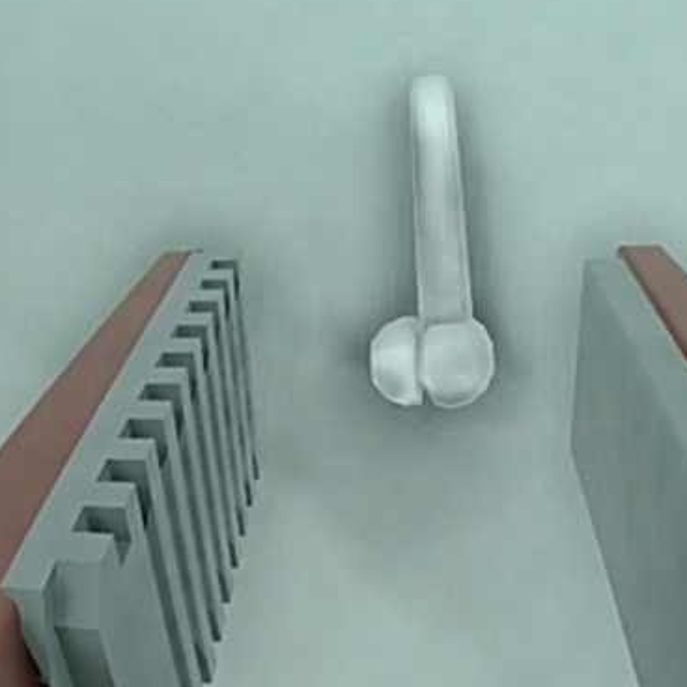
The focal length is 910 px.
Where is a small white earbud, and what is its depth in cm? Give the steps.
Location: (441, 348)
Edge pixels: (432, 75), (432, 399)
Size in the image = 399 - 75 = 324 px
Real size ≈ 2.8 cm
Distance from the camera = focal length · real size / size in the image = 910 · 2.8 / 324 = 7.9 cm
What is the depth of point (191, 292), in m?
0.06
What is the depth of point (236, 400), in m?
0.07
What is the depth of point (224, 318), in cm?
6.3
